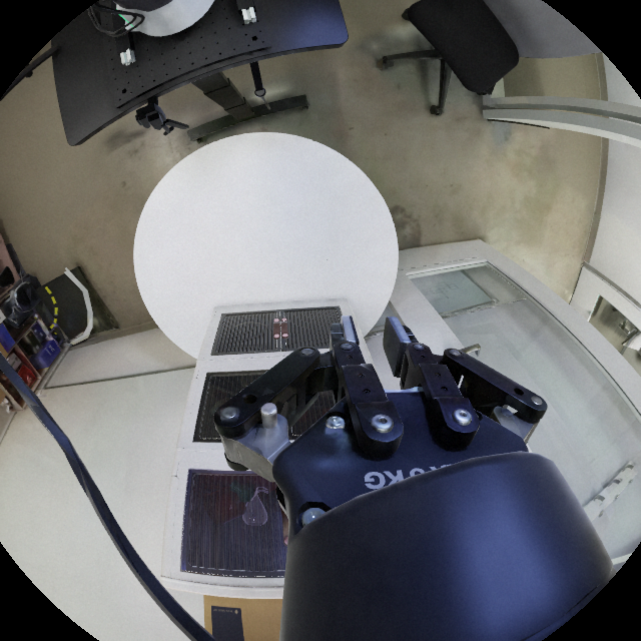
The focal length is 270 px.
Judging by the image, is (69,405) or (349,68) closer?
(349,68)

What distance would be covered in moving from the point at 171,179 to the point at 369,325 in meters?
0.847

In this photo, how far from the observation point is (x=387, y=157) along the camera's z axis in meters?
1.279

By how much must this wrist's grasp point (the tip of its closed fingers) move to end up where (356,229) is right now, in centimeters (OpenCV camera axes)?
(8.1, -28.8, 62.4)

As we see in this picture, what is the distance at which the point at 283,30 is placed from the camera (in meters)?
0.273

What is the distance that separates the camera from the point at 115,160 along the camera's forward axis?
1.024 meters

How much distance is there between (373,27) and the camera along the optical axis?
792mm

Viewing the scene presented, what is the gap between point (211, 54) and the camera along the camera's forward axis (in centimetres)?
27.3

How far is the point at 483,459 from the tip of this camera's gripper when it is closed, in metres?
0.134

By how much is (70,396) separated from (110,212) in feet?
3.866

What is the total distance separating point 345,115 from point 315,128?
173 millimetres

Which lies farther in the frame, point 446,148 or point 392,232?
point 446,148

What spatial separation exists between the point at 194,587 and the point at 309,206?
0.910 m

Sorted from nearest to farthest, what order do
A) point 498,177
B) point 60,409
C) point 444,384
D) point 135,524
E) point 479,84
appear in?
point 444,384 → point 135,524 → point 479,84 → point 60,409 → point 498,177

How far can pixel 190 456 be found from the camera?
0.439 m

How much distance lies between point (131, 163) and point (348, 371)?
1.703m

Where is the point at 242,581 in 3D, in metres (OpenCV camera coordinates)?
(-0.118, 0.398, 0.258)

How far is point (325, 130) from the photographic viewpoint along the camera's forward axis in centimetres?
116.2

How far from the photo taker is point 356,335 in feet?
0.453

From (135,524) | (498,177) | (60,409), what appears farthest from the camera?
(498,177)

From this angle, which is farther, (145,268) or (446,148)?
(446,148)

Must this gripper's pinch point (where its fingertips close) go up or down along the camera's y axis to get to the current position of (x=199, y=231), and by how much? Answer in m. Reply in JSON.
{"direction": "up", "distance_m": 0.275}

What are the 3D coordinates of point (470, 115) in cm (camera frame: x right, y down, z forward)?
(91.5, -125.2, 112.1)

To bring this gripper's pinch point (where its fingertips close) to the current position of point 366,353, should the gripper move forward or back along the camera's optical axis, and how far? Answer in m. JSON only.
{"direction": "forward", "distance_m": 0.538}

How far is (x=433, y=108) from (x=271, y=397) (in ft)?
5.536

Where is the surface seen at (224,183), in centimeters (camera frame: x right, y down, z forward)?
(-26.9, -38.4, 65.5)

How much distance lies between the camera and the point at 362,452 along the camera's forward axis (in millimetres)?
68
